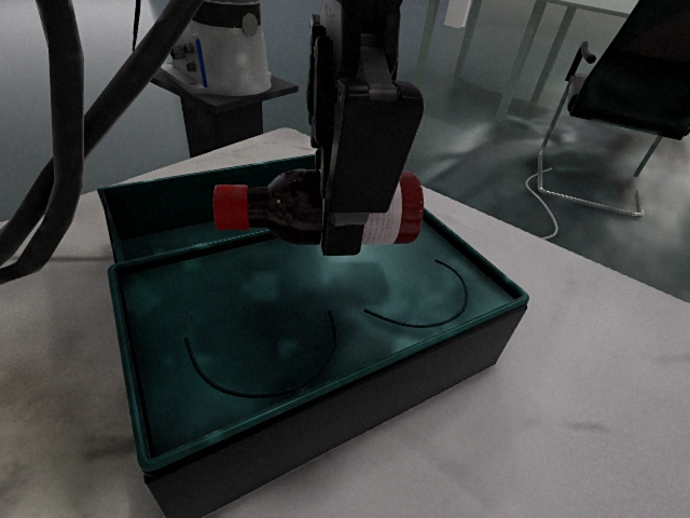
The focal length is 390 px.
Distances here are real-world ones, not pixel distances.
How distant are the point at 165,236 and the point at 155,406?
23.4cm

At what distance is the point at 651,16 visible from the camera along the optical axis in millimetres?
1455

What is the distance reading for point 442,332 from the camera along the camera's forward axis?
0.230 meters

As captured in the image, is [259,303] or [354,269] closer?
[259,303]

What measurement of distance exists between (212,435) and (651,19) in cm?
201.7

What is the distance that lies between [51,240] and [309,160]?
35.5cm

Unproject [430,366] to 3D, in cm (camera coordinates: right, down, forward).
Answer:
(5.4, 6.7, 24.4)

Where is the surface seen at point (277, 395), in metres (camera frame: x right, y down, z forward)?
(-0.034, 0.069, 0.197)

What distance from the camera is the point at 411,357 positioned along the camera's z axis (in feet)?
0.725

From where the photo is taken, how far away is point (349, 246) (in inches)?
8.48

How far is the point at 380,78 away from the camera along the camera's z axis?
133 mm

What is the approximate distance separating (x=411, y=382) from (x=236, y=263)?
0.140m

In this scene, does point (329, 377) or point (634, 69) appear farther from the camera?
point (634, 69)

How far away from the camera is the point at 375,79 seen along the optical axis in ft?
0.433

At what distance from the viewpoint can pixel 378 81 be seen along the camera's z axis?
13.2cm

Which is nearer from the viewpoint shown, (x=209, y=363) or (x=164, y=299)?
(x=209, y=363)

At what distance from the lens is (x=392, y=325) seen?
24.0cm
